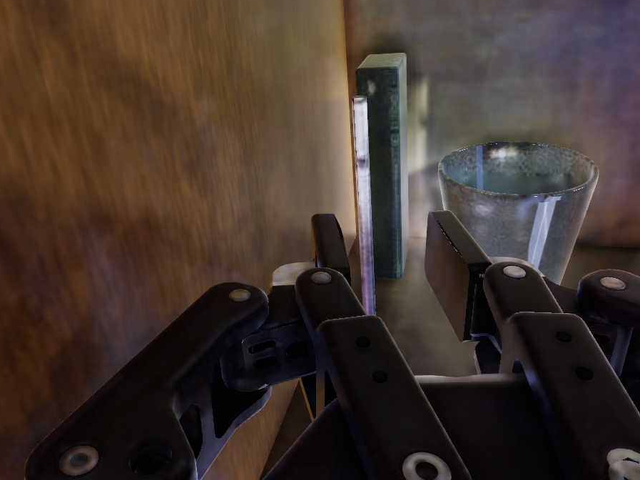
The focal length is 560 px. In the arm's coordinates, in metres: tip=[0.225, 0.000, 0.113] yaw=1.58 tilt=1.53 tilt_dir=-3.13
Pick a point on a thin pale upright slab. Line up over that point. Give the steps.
Thin pale upright slab: pixel (368, 297)
Where the gripper would land: (387, 476)
Offset right in the picture ≈ 0.001 m
Offset up in the picture ≈ 0.042 m
Picture right, in the arm's axes = (cos(yaw), sin(yaw)) = (cos(1.58), sin(1.58)) = (-0.009, 1.000)
Picture up, in the arm's axes = (-sin(yaw), cos(yaw)) = (-1.000, -0.009)
Move = offset right * picture right + offset up * picture up = 0.001 * (-0.009, 1.000) + 0.042 * (-1.000, -0.009) = (-0.042, 0.001) m
Target = tip + move = (0.225, 0.000) + (-0.042, 0.001) = (0.183, 0.001) m
Length of the move = sqrt((-0.042)^2 + 0.001^2) = 0.042 m
Lined up before the move (within 0.02 m)? 0.042 >= 0.02, so no
